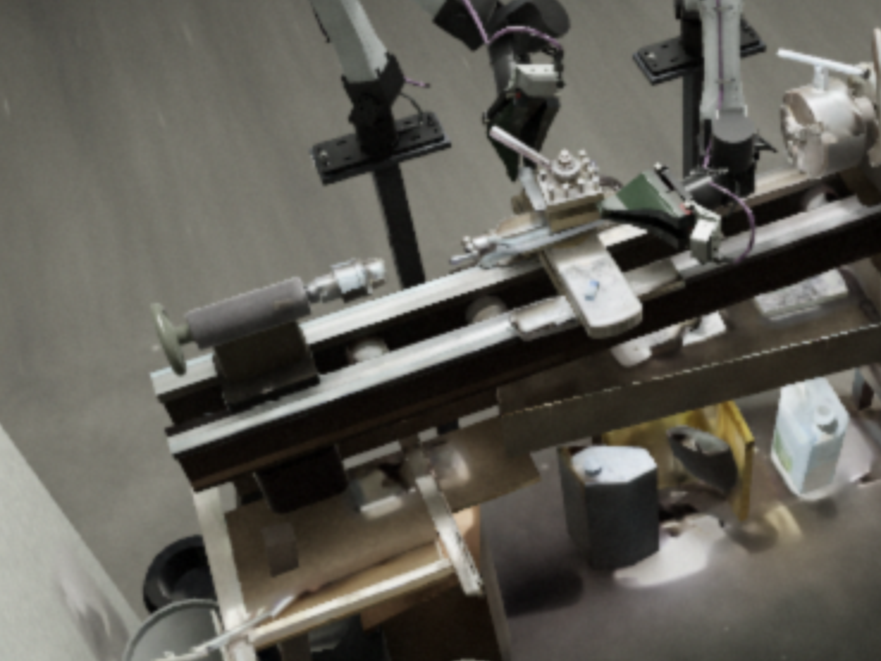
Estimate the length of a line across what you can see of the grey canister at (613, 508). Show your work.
Real span ≈ 21.4 cm
Edge pixels: (563, 508), (658, 508)
Span in the image = 658 - 563 = 95 px
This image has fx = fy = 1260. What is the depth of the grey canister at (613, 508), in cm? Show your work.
Distance = focal length * real span / span in the image = 1260 * 21.4 / 95 = 283.8 cm
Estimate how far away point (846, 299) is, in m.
2.024
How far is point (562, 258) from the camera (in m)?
1.757
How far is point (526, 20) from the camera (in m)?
1.705
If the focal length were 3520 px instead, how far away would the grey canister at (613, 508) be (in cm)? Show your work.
Distance = focal length * real span / span in the image = 3520 * 21.4 / 95 = 792.9 cm
